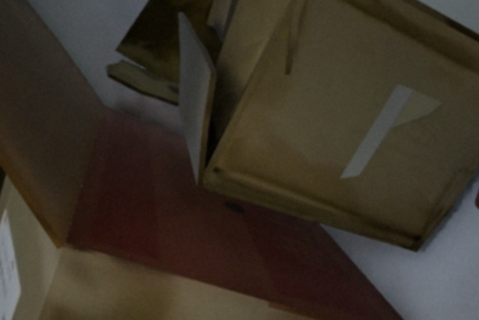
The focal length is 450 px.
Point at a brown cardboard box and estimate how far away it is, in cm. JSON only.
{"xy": [295, 97], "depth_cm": 19.8}
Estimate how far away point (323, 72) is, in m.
0.194
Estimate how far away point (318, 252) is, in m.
0.291
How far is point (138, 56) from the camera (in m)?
0.344
